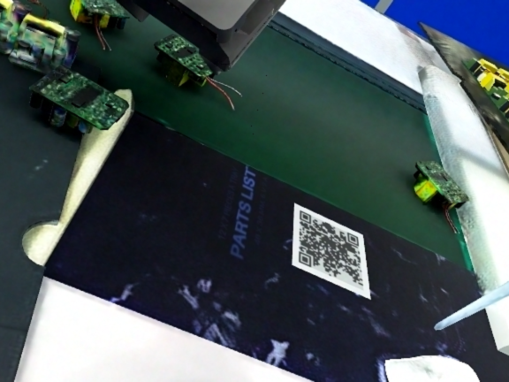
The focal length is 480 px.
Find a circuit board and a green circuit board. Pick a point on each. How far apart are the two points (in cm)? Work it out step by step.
Circuit board: pixel (32, 42), depth ≈ 30.9 cm
Green circuit board: pixel (84, 105), depth ≈ 27.4 cm
Difference in the image plane ≈ 6.4 cm
Depth difference = 30.9 − 27.4 = 3.5 cm
Straight-line distance = √(difference in the image plane² + depth difference²) = √(6.4² + 3.5²) = 7.3 cm
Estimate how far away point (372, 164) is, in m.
0.434
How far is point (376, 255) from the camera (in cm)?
33.9
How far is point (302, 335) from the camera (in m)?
0.260
